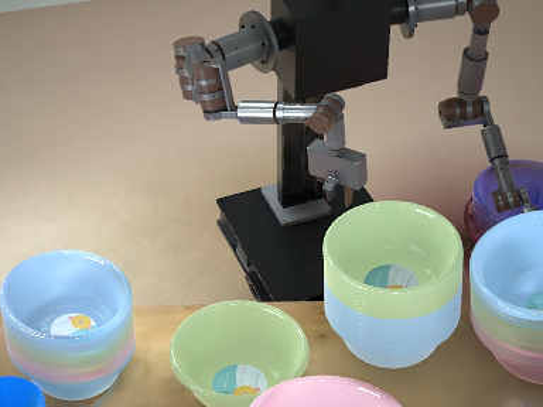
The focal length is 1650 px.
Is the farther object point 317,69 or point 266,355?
point 317,69

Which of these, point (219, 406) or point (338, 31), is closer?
point (219, 406)

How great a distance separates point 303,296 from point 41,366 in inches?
45.84

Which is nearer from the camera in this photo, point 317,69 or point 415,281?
point 415,281

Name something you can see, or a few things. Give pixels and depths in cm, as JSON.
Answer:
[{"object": "green bowl", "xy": [362, 245], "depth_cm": 425.6}]

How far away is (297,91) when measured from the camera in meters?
4.557

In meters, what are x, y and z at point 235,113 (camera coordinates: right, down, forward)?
(-0.088, -0.219, 4.020)

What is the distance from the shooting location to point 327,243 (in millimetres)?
4113

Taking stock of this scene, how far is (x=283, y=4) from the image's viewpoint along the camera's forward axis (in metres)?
4.460

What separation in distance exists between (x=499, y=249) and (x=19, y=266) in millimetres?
1220

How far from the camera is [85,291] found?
420.2cm

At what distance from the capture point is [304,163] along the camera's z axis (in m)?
5.109

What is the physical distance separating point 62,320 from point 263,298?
104.2 cm

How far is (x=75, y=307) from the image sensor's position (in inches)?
165.04

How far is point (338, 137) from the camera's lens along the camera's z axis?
156.88 inches

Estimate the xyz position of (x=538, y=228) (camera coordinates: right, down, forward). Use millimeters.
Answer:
(685, 64, 4242)

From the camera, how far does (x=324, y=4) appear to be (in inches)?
175.16

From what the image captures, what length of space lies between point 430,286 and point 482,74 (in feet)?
3.131
